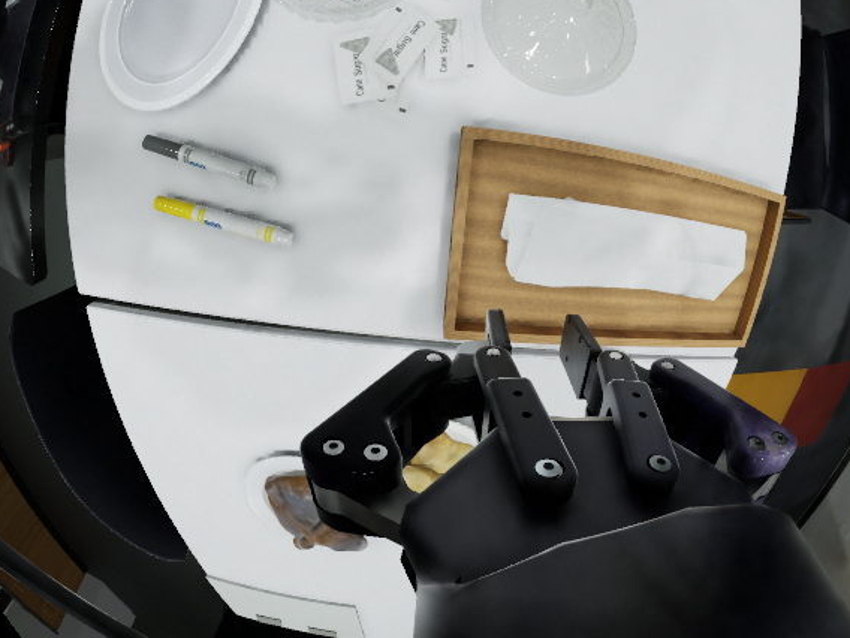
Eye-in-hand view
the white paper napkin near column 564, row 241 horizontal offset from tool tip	Right by 4.5cm.
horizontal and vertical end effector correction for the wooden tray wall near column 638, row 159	Right by 9.9cm, up by 7.7cm.
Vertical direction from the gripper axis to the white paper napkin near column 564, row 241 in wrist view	Up.
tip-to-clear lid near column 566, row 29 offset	Right by 3.8cm, up by 16.6cm, forward by 11.0cm.
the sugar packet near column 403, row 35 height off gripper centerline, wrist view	Up by 16.6cm.
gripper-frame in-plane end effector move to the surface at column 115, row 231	Left by 37.3cm, up by 3.8cm.
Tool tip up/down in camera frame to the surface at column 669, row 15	Up.
